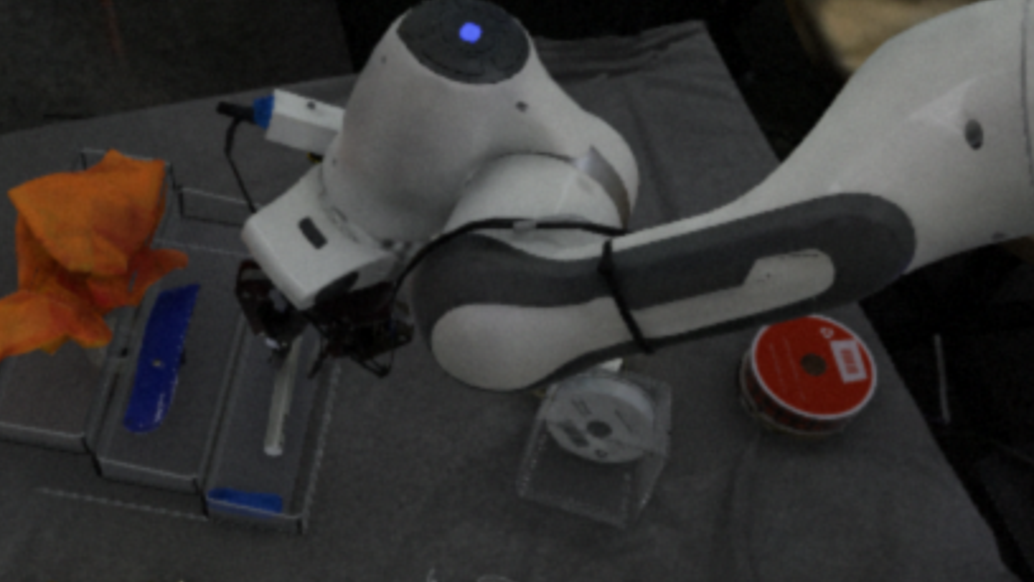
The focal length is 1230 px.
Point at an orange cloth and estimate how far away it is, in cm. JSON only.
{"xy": [74, 250], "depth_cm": 88.8}
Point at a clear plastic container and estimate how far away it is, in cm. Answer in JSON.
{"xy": [547, 463], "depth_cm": 96.1}
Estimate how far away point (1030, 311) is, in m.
1.89
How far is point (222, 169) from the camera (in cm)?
109.4
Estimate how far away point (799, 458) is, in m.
0.98
